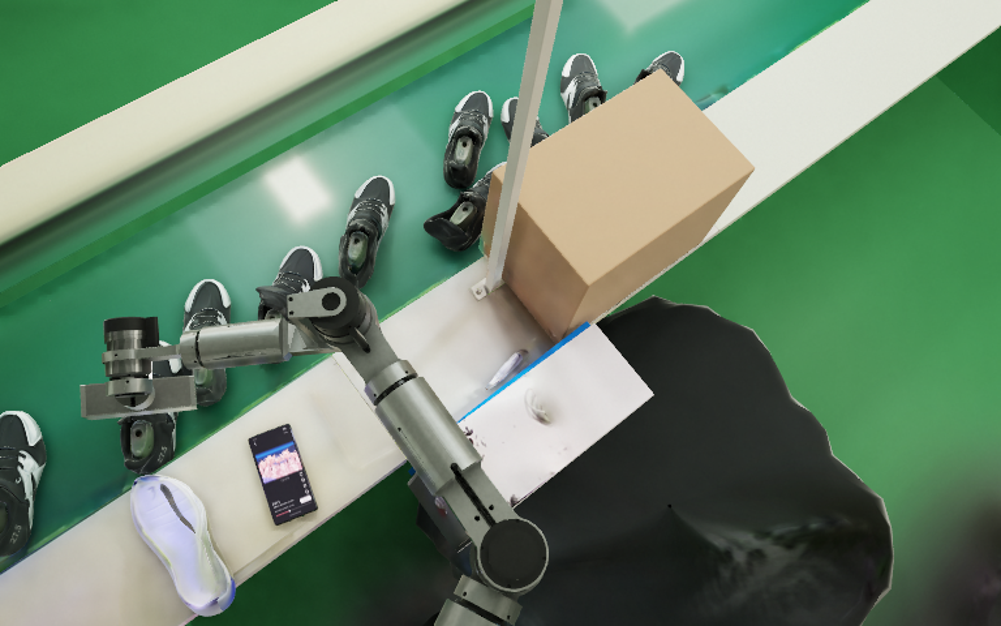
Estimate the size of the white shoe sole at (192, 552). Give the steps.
Actual span ≈ 25.7 cm
Opposite edges: (144, 476), (228, 607)
Apparent span = √((228 − 144)² + (607 − 476)²) = 156 px
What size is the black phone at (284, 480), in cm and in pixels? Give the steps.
Actual span ≈ 16.0 cm
Opposite edges: (267, 430), (297, 518)
Apparent span = √((297 − 267)² + (518 − 430)²) = 93 px
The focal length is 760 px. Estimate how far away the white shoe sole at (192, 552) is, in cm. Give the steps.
Distance from the camera = focal length × actual span ÷ apparent span = 760 × 25.7 ÷ 156 = 125.2 cm
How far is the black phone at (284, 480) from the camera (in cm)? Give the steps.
Distance from the camera = focal length × actual span ÷ apparent span = 760 × 16.0 ÷ 93 = 130.8 cm
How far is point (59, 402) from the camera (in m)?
1.356
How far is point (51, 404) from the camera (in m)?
1.353
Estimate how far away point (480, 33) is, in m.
1.710
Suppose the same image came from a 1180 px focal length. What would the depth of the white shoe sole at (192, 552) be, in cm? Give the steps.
Distance from the camera = focal length × actual span ÷ apparent span = 1180 × 25.7 ÷ 156 = 194.4 cm
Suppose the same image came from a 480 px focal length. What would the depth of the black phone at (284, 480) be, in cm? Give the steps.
Distance from the camera = focal length × actual span ÷ apparent span = 480 × 16.0 ÷ 93 = 82.6 cm
